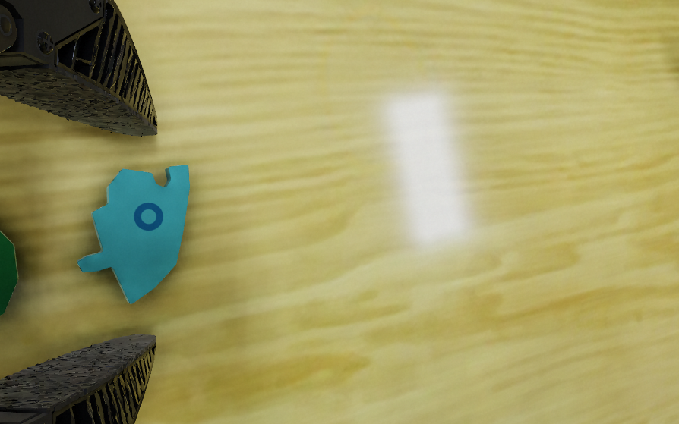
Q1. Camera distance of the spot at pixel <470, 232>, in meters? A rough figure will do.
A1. 0.28 m

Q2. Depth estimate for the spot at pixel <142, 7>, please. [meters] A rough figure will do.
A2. 0.21 m

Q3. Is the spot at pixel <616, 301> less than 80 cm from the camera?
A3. yes

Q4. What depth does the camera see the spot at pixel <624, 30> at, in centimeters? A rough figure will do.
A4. 34 cm

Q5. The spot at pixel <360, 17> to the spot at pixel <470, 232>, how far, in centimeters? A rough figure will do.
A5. 11 cm

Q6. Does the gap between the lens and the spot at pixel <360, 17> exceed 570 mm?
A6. no

